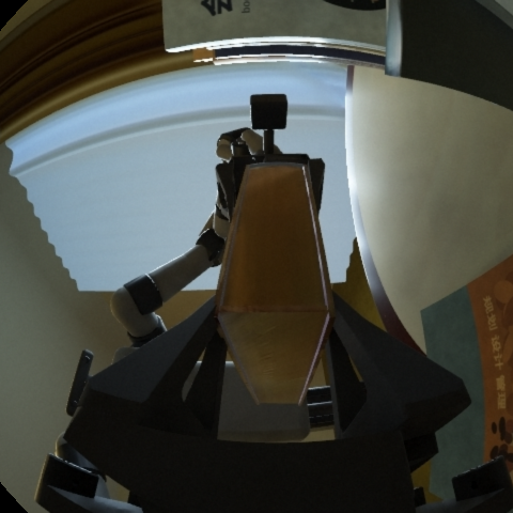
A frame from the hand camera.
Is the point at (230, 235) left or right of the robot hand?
left
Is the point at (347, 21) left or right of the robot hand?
right
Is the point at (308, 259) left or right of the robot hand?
right
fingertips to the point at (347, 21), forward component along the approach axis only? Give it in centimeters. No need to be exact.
approx. 10 centimeters
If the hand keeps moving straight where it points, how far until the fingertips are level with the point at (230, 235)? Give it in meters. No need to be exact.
approx. 0.02 meters
